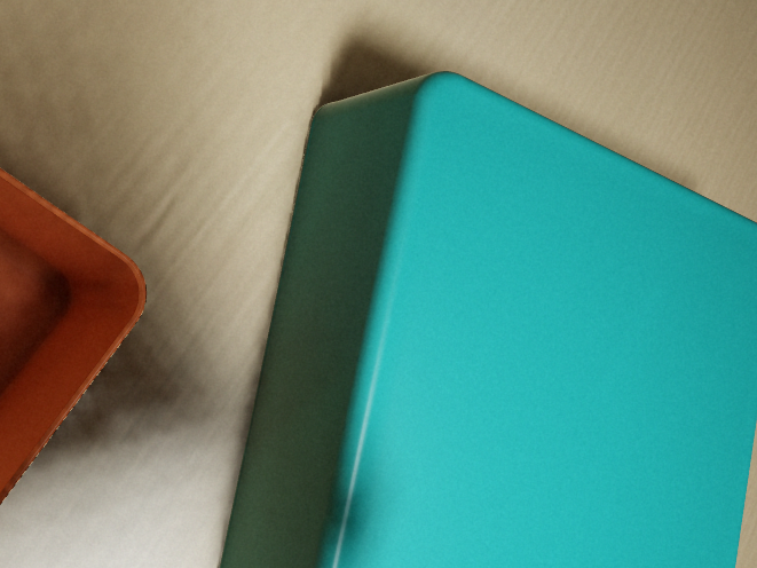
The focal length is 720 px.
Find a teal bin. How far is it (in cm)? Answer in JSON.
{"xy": [454, 297], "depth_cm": 22.7}
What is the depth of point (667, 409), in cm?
27.3
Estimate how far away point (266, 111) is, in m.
0.270
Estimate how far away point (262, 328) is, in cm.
26.9
